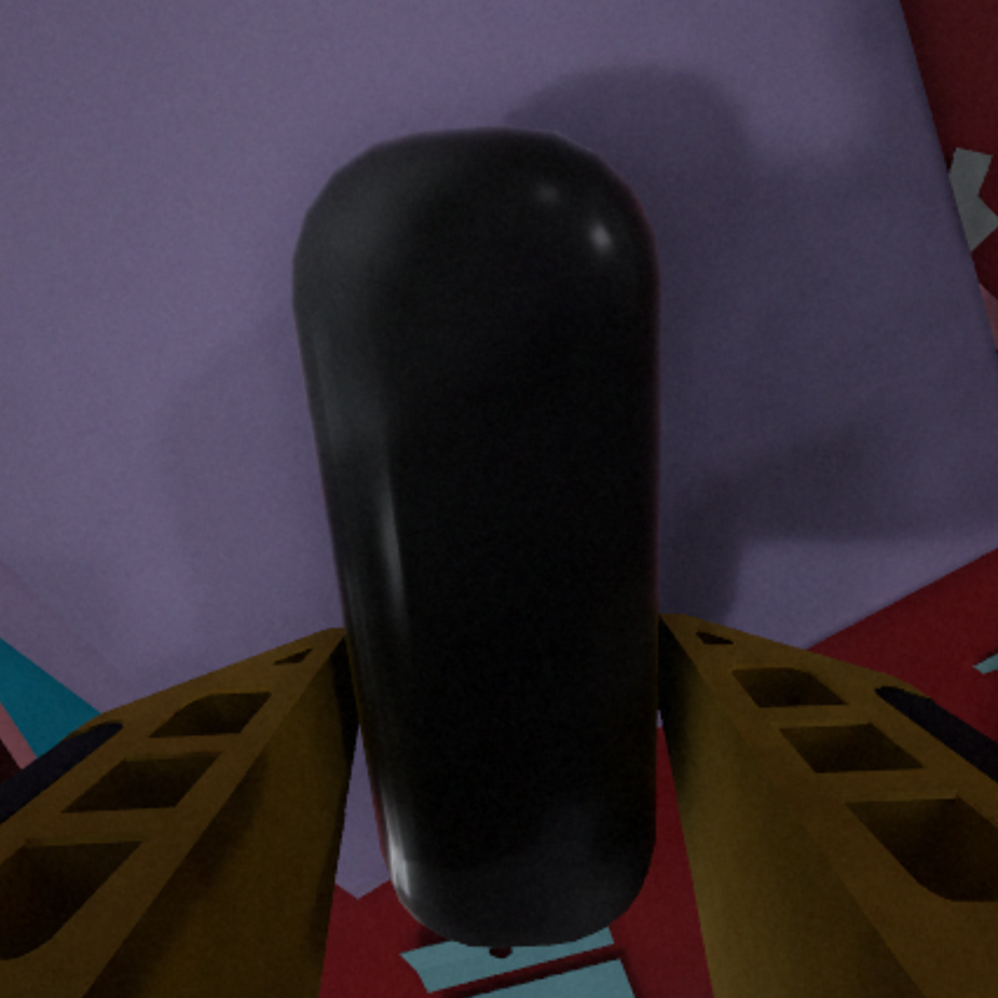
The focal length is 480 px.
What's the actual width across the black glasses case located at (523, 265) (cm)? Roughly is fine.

I'd say 5 cm.

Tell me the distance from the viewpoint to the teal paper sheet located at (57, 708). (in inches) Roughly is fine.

That's 5 in.

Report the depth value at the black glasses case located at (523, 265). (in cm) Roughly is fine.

5 cm from the camera.

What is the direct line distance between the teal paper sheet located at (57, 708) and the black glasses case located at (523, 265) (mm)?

Straight line: 164 mm.

